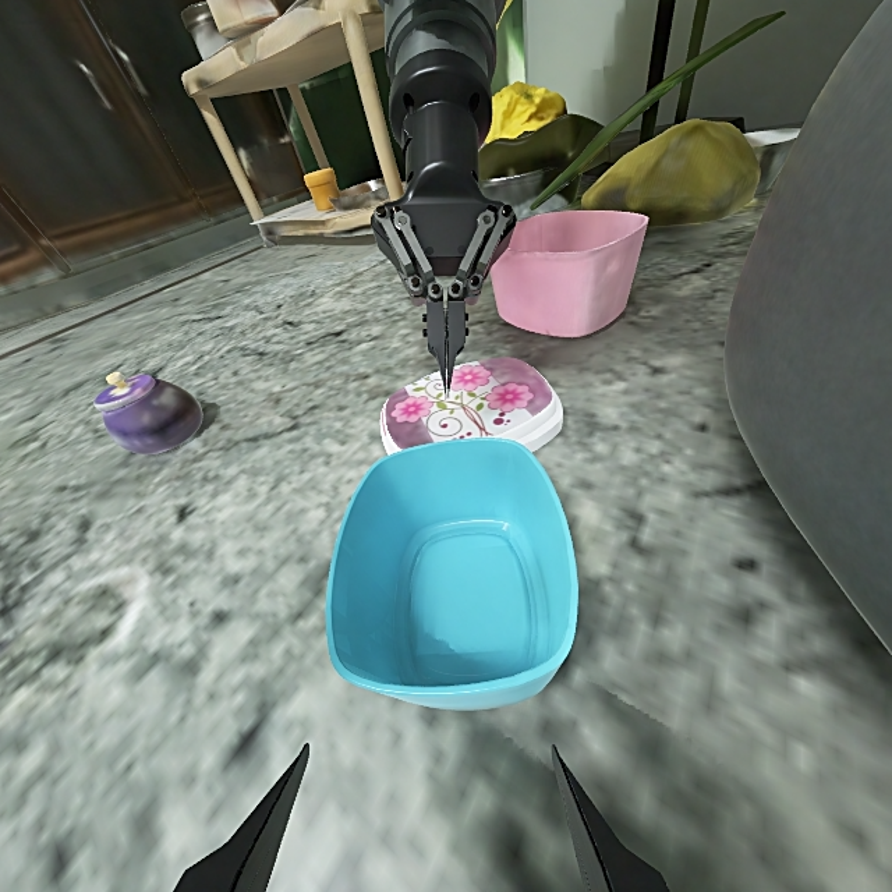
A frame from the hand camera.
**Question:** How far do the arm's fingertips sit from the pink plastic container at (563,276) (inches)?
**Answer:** 16 inches

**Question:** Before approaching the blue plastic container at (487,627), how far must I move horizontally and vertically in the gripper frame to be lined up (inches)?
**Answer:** right 1 inch and down 1 inch

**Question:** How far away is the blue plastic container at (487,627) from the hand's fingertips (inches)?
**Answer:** 4 inches

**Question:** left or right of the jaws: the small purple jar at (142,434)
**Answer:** left

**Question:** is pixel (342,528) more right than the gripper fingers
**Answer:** nope

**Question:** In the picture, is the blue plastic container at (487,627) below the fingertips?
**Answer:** nope

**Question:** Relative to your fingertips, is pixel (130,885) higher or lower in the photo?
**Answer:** lower

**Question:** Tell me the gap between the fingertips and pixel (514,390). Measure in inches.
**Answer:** 11 inches

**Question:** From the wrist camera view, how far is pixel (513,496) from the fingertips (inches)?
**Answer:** 6 inches

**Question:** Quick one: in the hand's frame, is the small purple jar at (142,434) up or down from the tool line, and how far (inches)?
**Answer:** up 3 inches

